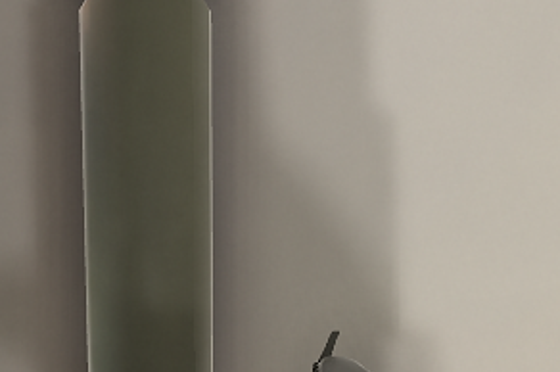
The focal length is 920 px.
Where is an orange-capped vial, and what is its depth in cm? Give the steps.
Location: (156, 73)
Opposite edges: (84, 213), (212, 213)
Span in the image = 212 − 84 = 128 px
Actual span ≈ 1.4 cm
Depth = focal length × actual span / span in the image = 920 × 1.4 / 128 = 10.1 cm
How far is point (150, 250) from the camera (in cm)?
9.9
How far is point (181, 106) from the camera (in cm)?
9.8
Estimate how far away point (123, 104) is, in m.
0.097
